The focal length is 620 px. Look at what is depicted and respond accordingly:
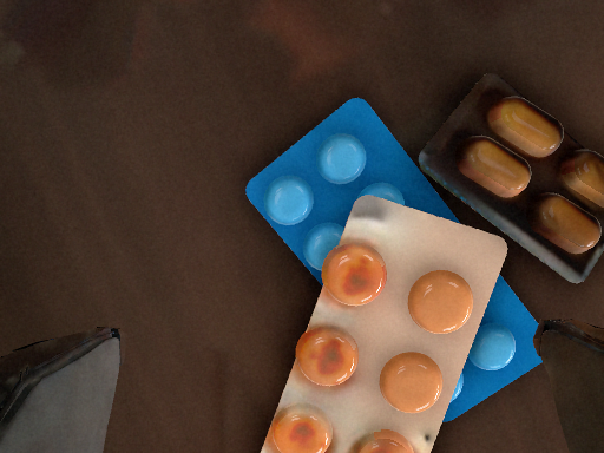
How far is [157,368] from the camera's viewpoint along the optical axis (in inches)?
7.04

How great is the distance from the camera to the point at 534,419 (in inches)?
7.18

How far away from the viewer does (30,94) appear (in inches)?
6.60

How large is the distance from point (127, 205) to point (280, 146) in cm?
4.5

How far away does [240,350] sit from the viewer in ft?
0.585

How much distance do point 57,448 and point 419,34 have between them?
13.9 cm

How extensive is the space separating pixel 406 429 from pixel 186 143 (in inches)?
3.98

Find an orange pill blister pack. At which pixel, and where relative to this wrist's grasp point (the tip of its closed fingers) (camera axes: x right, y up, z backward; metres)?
(367, 330), offset (0.014, -0.013, -0.077)

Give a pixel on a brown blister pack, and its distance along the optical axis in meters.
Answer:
(565,183), 0.165 meters

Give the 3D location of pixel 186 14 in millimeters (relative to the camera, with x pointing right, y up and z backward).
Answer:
(-31, 57, -165)

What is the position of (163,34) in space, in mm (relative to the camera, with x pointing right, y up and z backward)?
(-37, 51, -166)

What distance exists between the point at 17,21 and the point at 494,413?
0.568 ft

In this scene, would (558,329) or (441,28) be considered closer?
(558,329)

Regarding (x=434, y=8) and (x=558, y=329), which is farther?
(x=434, y=8)

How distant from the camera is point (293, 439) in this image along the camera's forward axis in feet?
0.566

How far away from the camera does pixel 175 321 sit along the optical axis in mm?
177

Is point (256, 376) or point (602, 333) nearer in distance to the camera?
point (602, 333)

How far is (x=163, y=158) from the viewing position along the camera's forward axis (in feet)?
0.559

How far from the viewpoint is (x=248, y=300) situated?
0.579ft
